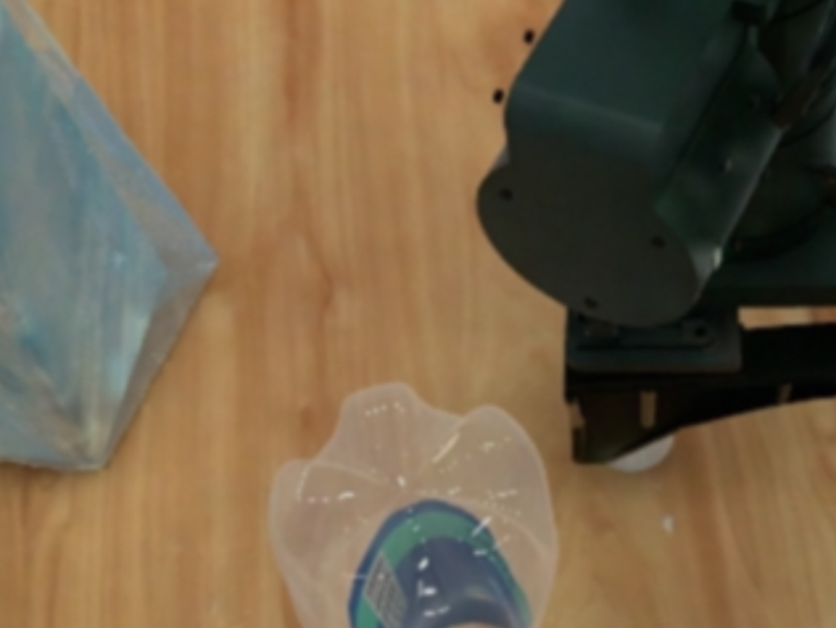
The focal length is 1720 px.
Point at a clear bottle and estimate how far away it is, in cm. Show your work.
Location: (391, 513)
Edge pixels: (298, 619), (556, 562)
Size in pixels = sqrt((556 - 298)^2 + (619 - 562)^2) = 264 px
Actual size: about 5.5 cm
Distance from the camera = focal length * actual size / size in pixels = 1720 * 5.5 / 264 = 35.8 cm
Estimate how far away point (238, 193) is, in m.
0.718
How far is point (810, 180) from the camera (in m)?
0.473
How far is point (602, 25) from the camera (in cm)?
38.3
